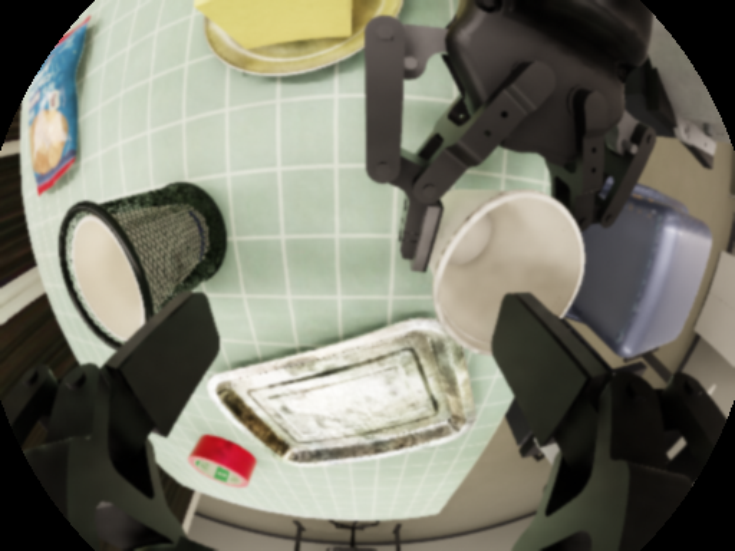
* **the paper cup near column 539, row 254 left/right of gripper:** Right.
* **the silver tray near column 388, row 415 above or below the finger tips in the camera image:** Below.
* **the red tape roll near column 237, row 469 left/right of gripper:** Left.
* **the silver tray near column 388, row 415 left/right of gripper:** Right.
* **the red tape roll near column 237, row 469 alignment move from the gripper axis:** 17.5 cm to the left, 31.3 cm down.
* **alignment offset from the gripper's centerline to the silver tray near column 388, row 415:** 2.7 cm to the right, 19.8 cm down.
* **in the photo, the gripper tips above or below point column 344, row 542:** Above.
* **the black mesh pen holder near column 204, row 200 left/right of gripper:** Left.
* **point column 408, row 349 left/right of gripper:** Right.
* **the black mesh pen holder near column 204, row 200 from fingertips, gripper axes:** 11.1 cm to the left, 2.6 cm up, 10.2 cm forward.
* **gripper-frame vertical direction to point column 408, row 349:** Down.
